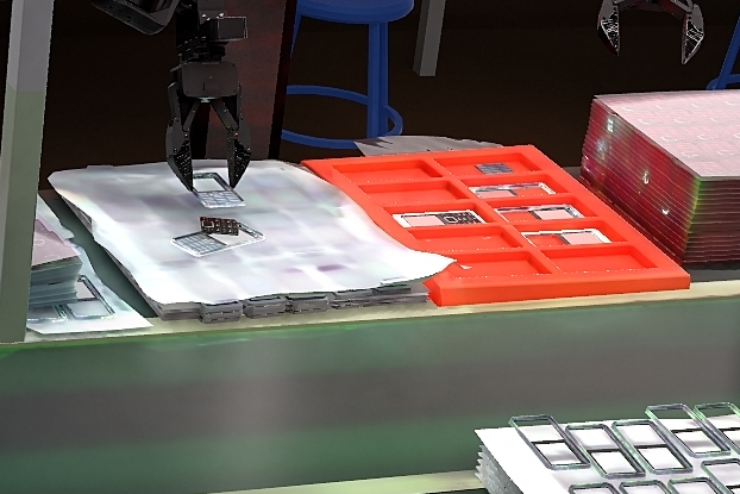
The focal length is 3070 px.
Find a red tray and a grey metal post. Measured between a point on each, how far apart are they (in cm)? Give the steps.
Red tray: pixel (625, 268), depth ≈ 422.2 cm
Grey metal post: pixel (24, 158), depth ≈ 365.8 cm
Difference in the image plane ≈ 76.1 cm
Depth difference = 422.2 - 365.8 = 56.4 cm
Straight-line distance = √(difference in the image plane² + depth difference²) = √(76.1² + 56.4²) = 94.7 cm
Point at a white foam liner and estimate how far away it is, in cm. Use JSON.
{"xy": [326, 232], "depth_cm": 414.4}
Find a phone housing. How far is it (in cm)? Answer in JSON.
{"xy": [219, 185], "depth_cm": 412.9}
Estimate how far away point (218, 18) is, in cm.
398.9
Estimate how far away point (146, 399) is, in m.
3.67
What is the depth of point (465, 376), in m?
3.85
